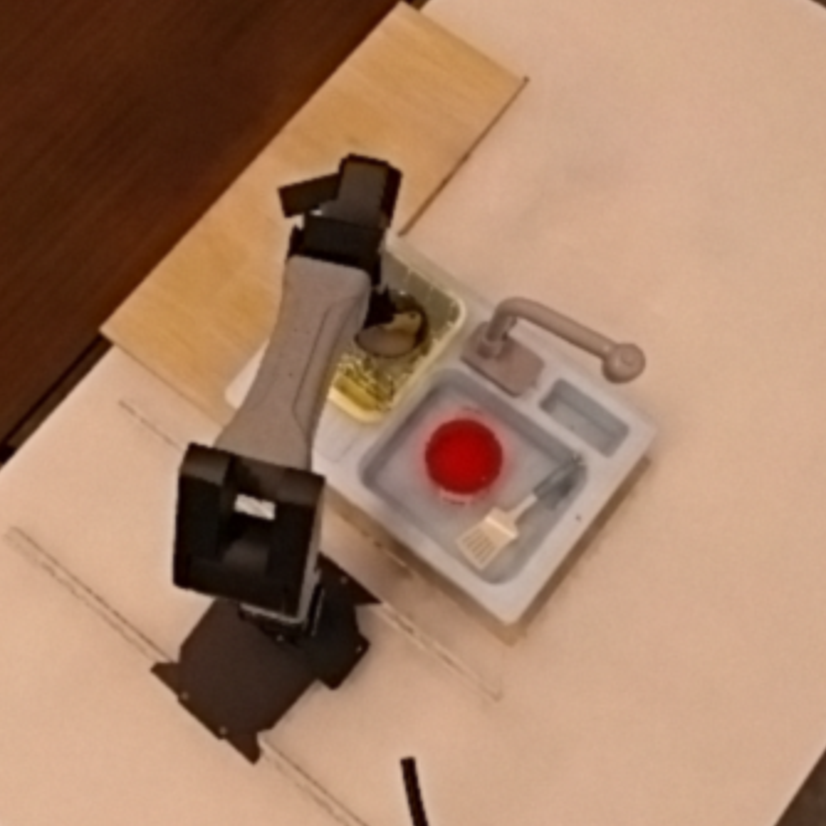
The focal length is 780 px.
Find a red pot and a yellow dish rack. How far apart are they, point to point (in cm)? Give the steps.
Red pot: at (453, 446), depth ≈ 92.0 cm
Yellow dish rack: at (340, 399), depth ≈ 87.0 cm
Gap across the image ≈ 14.6 cm
Depth gap = 92.0 − 87.0 = 5.0 cm
Total distance = √(gap across the image² + depth gap²) = √(14.6² + 5.0²) = 15.4 cm
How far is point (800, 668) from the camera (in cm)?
88.5
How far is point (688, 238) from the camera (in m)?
1.009
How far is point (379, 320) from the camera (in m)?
0.788
